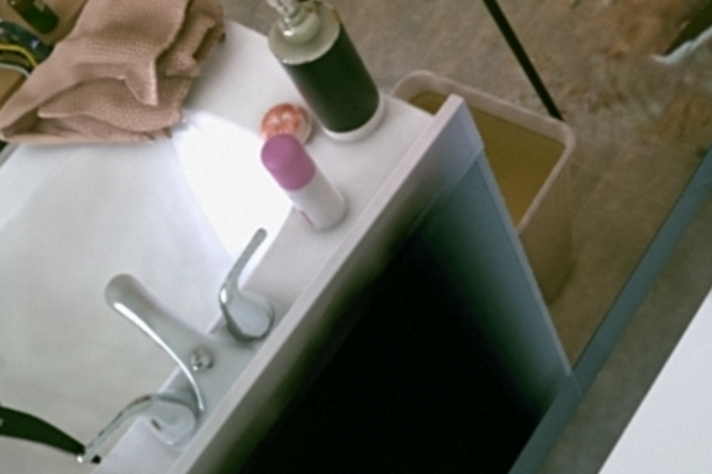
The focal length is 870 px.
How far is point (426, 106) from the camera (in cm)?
149.8
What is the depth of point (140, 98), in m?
0.91
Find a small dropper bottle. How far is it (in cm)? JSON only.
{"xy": [26, 3], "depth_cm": 109.6}
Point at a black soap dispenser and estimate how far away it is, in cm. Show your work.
Position in the image: (331, 77)
Endpoints: (298, 91), (357, 53)
Apparent span = √((357 - 298)² + (91 - 53)²) = 70 px
Physical span ≈ 6.3 cm
Depth = focal length · physical span / apparent span = 870 · 6.3 / 70 = 78.3 cm
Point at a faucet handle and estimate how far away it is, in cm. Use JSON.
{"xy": [251, 324], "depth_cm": 73.2}
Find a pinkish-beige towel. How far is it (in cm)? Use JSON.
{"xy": [96, 78], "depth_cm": 94.5}
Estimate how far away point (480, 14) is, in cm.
200.8
